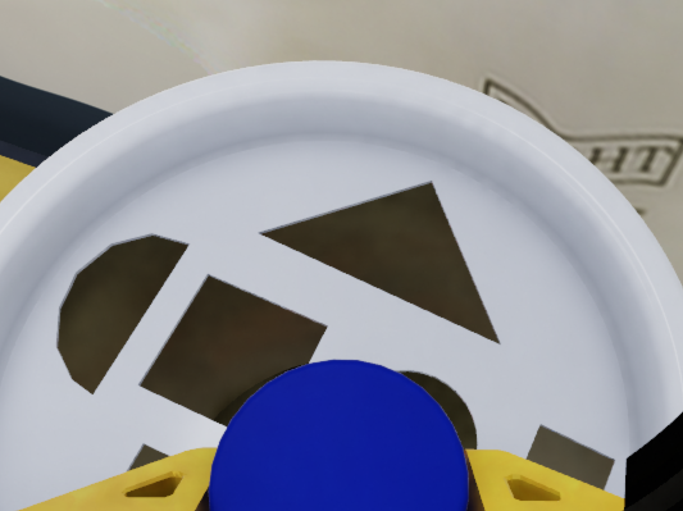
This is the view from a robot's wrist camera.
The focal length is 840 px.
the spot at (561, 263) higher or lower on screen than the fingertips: higher
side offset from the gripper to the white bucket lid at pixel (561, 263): right: 49 mm
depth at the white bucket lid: 213 mm
